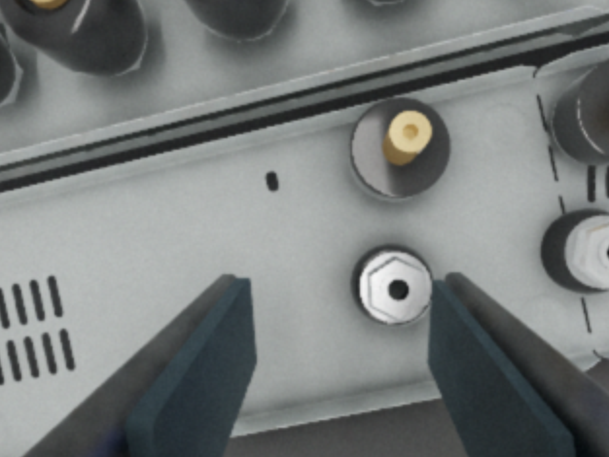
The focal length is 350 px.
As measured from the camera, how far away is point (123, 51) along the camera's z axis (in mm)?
104

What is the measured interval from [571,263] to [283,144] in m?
0.106

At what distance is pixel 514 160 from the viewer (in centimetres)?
12.3

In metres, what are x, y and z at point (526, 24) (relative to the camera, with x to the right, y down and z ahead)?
(0.066, -0.060, 0.104)

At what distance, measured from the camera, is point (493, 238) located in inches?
4.82

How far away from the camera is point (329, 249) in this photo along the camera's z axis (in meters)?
0.128

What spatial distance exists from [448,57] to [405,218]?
6.0 centimetres

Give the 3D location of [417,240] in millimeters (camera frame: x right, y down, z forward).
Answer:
(41, 5, 125)

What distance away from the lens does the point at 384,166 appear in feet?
0.363

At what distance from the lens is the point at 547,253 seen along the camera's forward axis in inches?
4.56

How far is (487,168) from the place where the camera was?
12.4 centimetres

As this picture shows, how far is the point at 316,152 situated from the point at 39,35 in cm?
8.2

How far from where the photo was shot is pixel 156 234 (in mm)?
134

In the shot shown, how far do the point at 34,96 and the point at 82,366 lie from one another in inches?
3.93

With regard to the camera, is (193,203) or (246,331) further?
(193,203)

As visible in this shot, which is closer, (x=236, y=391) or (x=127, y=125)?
(x=236, y=391)

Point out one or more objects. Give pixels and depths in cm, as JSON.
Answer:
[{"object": "black collar", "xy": [386, 310], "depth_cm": 11.1}]

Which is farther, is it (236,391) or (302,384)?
(302,384)
